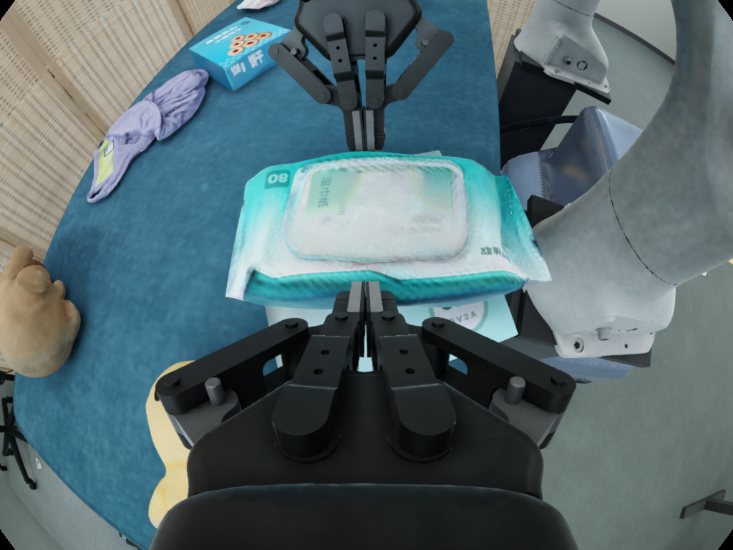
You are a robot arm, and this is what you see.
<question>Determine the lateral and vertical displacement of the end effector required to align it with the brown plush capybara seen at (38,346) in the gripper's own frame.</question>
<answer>0.392m to the left; 0.086m down.</answer>
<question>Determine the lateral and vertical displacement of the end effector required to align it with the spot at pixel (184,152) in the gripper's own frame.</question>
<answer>0.268m to the left; 0.108m up.</answer>
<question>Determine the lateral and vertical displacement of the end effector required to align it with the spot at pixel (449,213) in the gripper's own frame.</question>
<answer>0.048m to the right; 0.042m up.</answer>
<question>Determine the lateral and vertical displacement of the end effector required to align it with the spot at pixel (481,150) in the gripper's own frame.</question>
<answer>0.150m to the right; 0.096m up.</answer>
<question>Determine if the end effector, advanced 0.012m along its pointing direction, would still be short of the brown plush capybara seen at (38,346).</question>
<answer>Yes.</answer>
